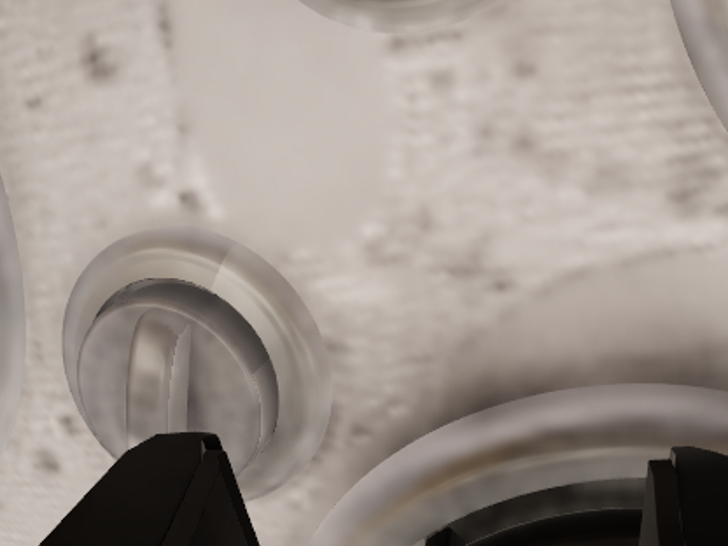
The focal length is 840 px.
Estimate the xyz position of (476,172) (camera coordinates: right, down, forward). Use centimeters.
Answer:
(1.8, -1.6, 13.4)

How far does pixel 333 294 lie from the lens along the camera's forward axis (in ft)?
0.476

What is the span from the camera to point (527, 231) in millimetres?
135

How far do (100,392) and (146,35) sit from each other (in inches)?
2.49

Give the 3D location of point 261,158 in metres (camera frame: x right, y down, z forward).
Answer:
(-0.018, -0.019, 0.142)

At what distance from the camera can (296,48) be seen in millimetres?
135

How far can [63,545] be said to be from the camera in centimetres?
7.3

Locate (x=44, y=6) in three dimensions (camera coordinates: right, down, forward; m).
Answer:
(-0.061, -0.046, 0.144)

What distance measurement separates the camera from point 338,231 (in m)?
0.142

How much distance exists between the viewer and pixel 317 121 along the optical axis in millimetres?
138

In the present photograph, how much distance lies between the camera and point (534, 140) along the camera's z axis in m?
0.131

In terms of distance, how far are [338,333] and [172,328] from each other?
0.029m

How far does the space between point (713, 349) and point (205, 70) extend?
3.87 inches

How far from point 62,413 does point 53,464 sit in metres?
0.013

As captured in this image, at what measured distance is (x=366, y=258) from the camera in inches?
5.59

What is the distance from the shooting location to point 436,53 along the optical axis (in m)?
0.130
